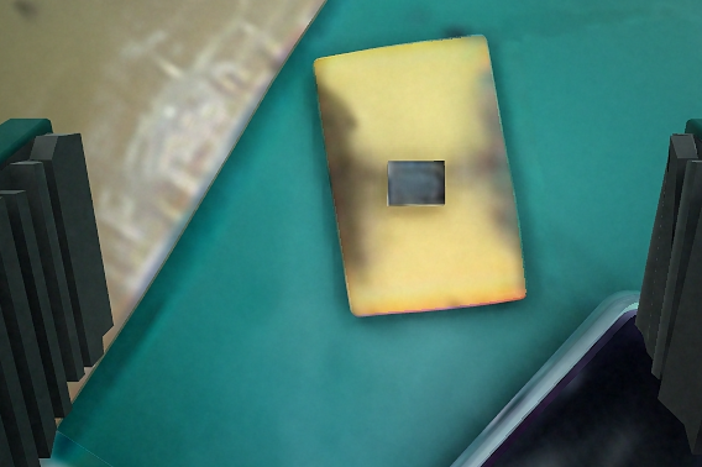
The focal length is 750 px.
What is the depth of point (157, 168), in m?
0.176
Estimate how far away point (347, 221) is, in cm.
17.5
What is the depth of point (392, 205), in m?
0.173
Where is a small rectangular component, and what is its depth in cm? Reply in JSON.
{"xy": [427, 190], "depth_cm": 17.1}
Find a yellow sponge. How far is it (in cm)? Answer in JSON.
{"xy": [404, 92], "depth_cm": 17.7}
